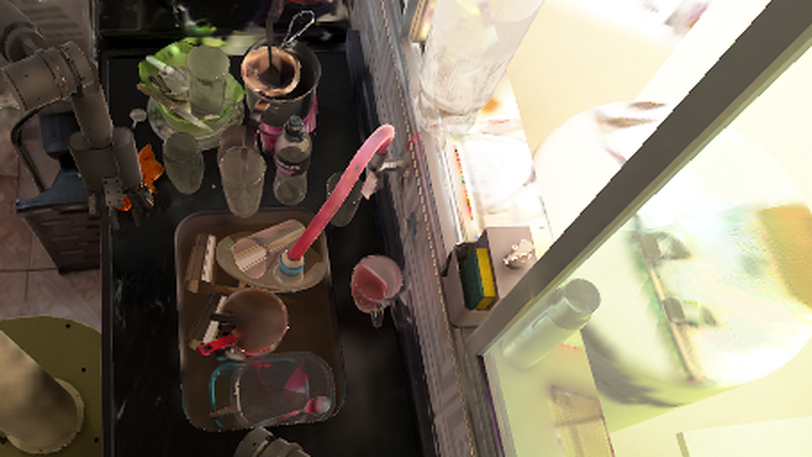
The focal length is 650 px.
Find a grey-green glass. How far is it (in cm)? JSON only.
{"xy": [181, 174], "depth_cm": 121.8}
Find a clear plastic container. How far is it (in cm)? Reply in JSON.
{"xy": [266, 398], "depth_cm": 122.3}
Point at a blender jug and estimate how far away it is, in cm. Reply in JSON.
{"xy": [457, 66], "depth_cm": 95.3}
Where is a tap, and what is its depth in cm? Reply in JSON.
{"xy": [286, 272], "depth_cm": 101.5}
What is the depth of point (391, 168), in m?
1.149
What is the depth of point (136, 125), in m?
1.350
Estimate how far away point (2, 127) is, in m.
2.071
